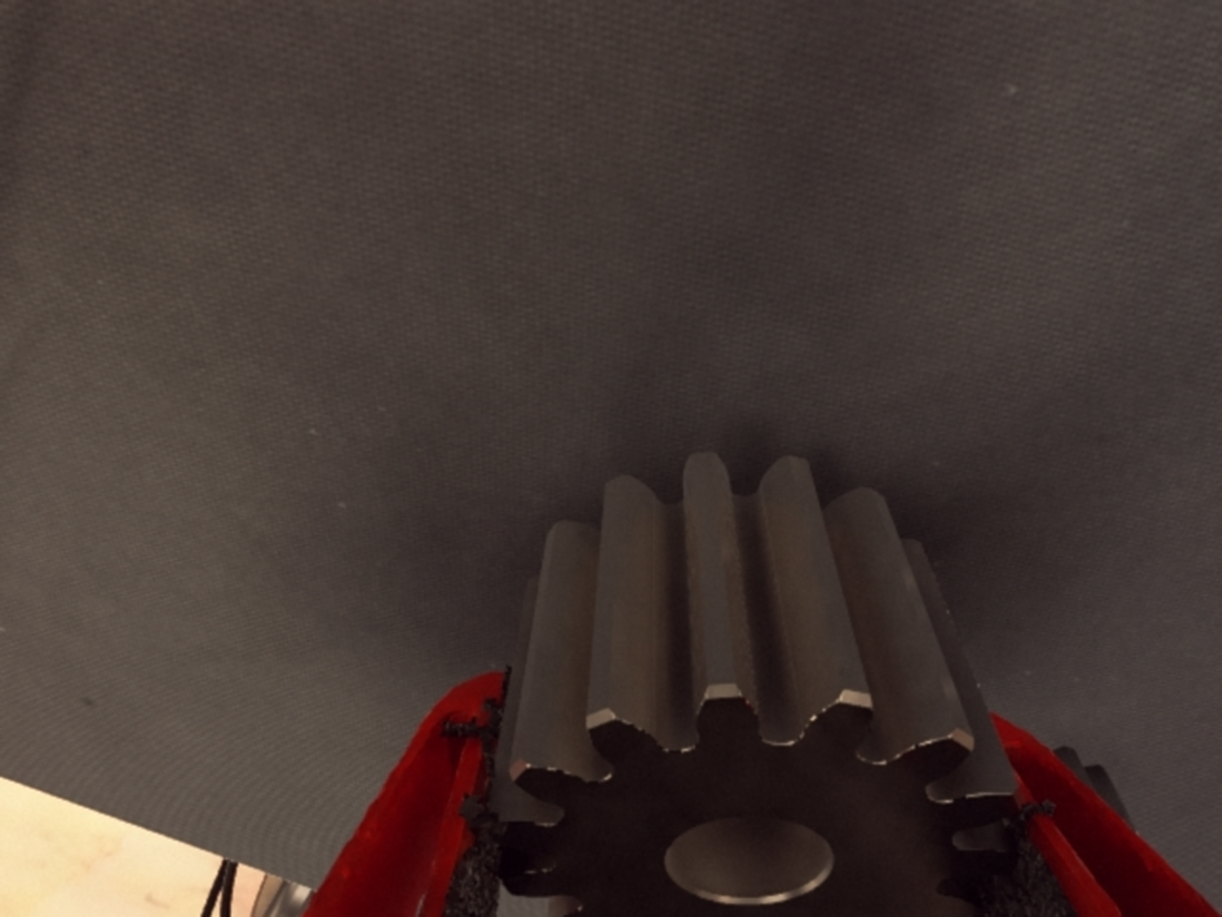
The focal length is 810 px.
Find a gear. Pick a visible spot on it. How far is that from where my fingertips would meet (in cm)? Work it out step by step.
Where the fingertips would meet: at (721, 741), depth ≈ 10.0 cm
Gear: at (676, 776), depth ≈ 6.9 cm
Ahead = object depth - fingertip depth = 6.9 - 10.0 = -3.1 cm
Right of the fingertips ≈ -0.8 cm
Down from the fingertips ≈ -0.8 cm
Distance = √(ahead² + right² + down²) = √((-3.1)² + (-0.8)² + (-0.8)²) = 3.3 cm
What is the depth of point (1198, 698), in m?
0.13
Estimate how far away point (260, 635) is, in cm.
12.8
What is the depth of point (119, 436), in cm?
10.8
